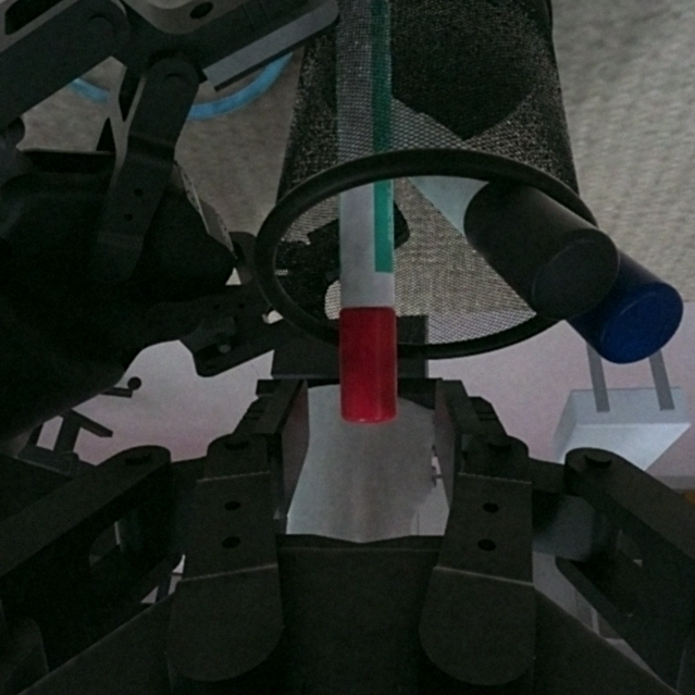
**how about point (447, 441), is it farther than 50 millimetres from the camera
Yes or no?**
yes

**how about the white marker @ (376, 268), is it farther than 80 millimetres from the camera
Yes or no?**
yes

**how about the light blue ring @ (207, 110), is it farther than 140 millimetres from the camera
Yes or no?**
yes

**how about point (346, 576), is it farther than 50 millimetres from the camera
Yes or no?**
yes

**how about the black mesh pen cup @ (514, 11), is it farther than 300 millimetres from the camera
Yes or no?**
no

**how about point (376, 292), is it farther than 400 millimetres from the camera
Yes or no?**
no

